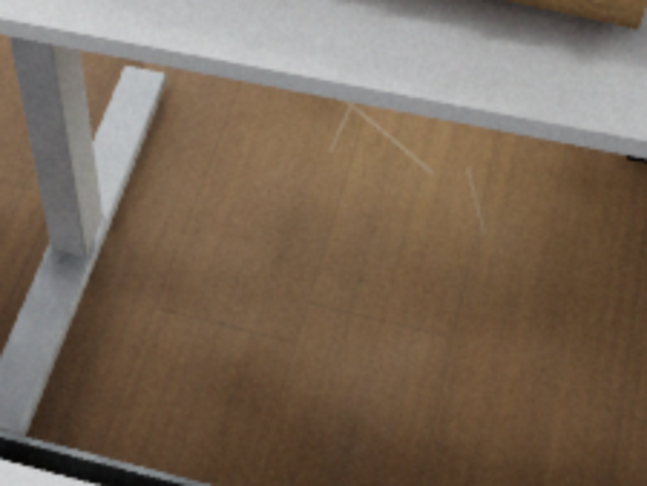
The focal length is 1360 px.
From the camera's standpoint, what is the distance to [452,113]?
943 millimetres

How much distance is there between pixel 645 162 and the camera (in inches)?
73.93

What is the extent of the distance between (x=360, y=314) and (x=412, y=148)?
0.921ft

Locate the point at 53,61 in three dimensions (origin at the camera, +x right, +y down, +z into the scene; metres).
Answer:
(-0.286, -0.192, 1.415)

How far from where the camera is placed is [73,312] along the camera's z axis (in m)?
1.684

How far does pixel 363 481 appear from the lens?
1.593 m

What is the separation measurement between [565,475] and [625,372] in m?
0.163

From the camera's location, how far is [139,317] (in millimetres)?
1703

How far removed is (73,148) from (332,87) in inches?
26.39

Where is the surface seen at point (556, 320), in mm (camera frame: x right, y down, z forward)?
(284, 95, 1732)

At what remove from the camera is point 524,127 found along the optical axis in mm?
939

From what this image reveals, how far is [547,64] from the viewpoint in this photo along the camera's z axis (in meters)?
0.961

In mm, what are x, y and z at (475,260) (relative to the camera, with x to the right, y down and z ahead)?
(192, 21, 1778)

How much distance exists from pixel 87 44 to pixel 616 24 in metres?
0.376

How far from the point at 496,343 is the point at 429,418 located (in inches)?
5.34

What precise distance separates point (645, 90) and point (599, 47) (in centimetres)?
4.7

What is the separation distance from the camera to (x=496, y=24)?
981 mm

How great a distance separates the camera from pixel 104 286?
5.667 feet
